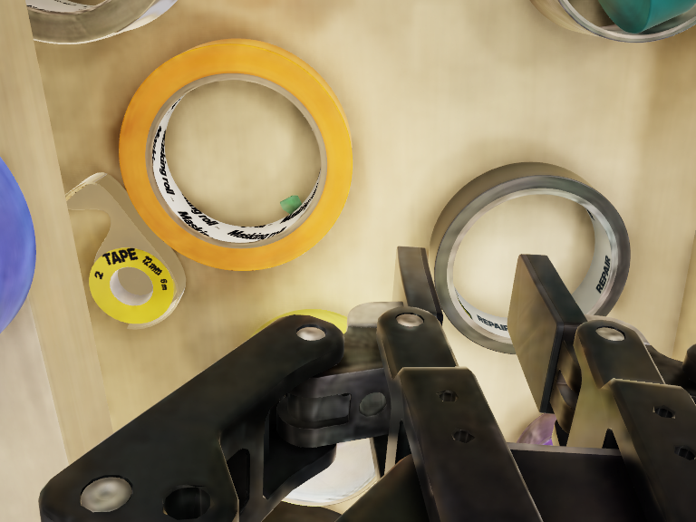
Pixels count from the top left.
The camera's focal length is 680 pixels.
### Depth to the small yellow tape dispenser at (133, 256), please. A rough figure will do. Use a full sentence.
The range from the camera to the small yellow tape dispenser at (133, 256) is 34 centimeters.

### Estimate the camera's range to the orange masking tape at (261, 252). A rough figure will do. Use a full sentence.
The z-distance from the camera to the orange masking tape at (261, 252) is 32 centimeters.

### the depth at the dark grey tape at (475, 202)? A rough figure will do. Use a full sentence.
Measured from the camera, the dark grey tape at (475, 202) is 31 centimeters away.

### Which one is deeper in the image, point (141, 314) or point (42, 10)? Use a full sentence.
Of point (42, 10) and point (141, 314), the one farther from the camera is point (141, 314).

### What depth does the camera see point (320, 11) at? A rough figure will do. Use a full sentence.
Point (320, 11) sits 30 centimeters from the camera.

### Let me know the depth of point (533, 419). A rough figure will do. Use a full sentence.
The camera sees point (533, 419) at a depth of 39 centimeters.

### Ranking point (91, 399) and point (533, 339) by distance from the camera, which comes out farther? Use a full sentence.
Of the pair point (91, 399) and point (533, 339), the one farther out is point (91, 399).

